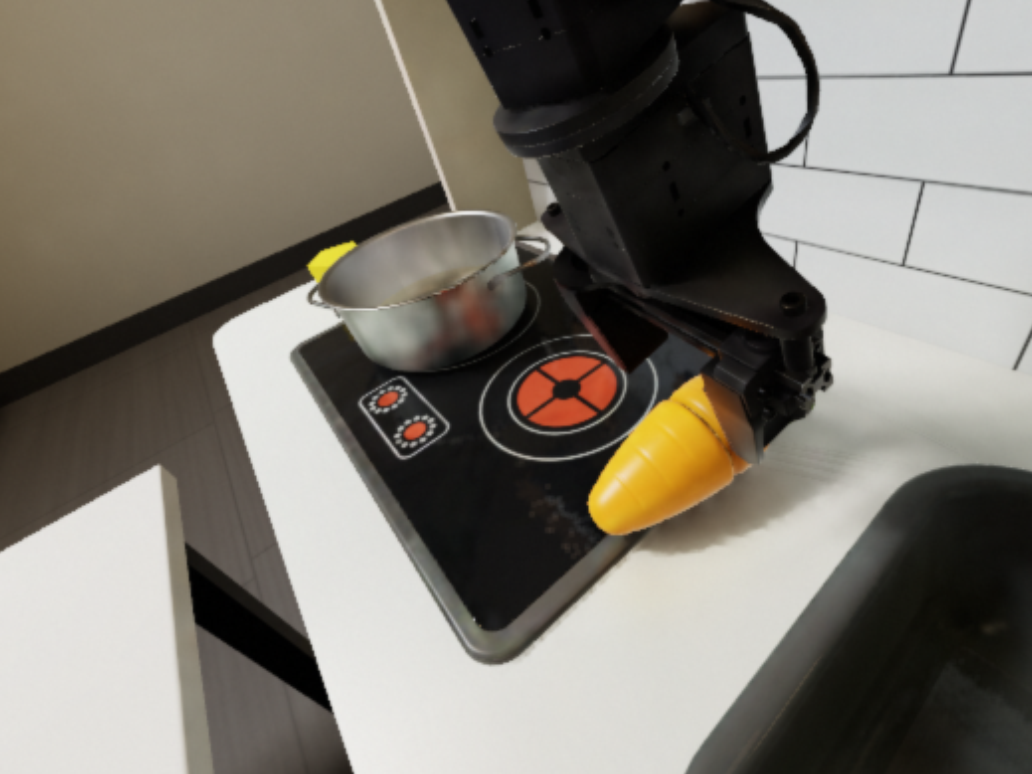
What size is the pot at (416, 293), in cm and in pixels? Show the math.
Real span ≈ 12.3 cm
Opposite edges: (365, 355), (500, 211)
Apparent span = √((500 − 365)² + (355 − 211)²) = 197 px
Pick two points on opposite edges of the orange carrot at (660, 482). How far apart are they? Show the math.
Real span ≈ 3.1 cm
Opposite edges: (622, 443), (687, 509)
Apparent span = √((687 − 622)² + (509 − 443)²) = 93 px
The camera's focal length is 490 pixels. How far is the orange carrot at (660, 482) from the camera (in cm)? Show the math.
Distance from the camera = focal length × real span ÷ apparent span = 490 × 3.1 ÷ 93 = 16.3 cm
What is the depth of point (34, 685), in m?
0.32
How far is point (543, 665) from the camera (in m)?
0.15
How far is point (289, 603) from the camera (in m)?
0.82
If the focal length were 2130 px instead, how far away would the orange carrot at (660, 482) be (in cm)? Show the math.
Distance from the camera = focal length × real span ÷ apparent span = 2130 × 3.1 ÷ 93 = 71.0 cm
